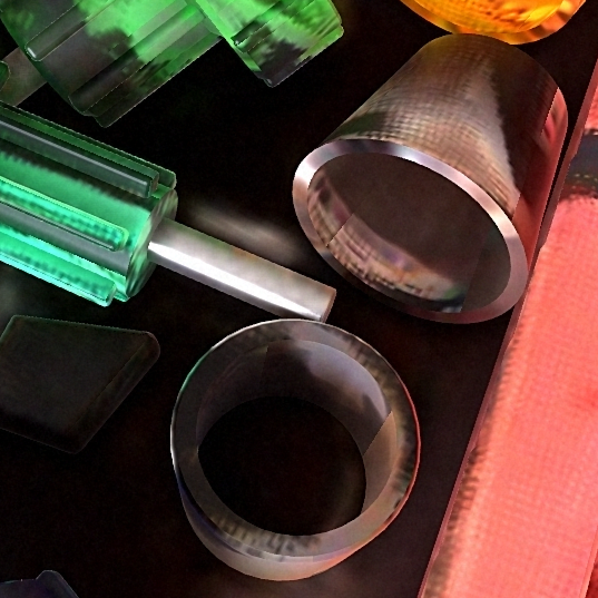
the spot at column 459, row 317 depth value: 9.4 inches
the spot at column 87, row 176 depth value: 8.4 inches
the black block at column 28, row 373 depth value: 8.7 inches
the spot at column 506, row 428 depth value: 7.2 inches
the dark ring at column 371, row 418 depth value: 8.7 inches
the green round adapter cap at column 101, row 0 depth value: 8.7 inches
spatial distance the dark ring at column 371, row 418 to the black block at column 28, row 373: 2.3 inches
